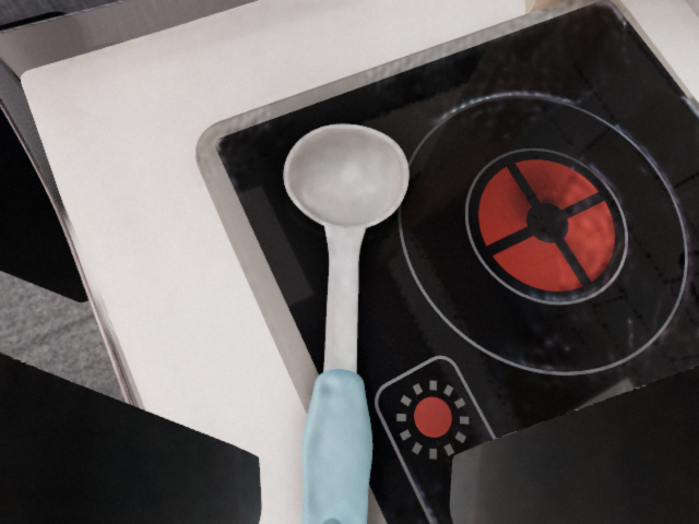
What's the depth to the spot at pixel x=386, y=332, in millimetres? 139
What's the depth to the spot at pixel x=547, y=154, in millimetres? 165
What's the depth to the spot at pixel x=498, y=7, in millimetres? 190
What's the depth to the spot at pixel x=443, y=301, in millimetres? 144
What's the depth to the spot at pixel x=249, y=391, in millimetres? 134
What's the depth to the spot at pixel x=494, y=464, in millimetres? 55
Is the spot at pixel x=591, y=386 nearer than 110mm to the camera or not? (yes/no) no
What is the direct line distance between the spot at pixel x=591, y=386 and the spot at pixel x=494, y=464, in millimetres? 105
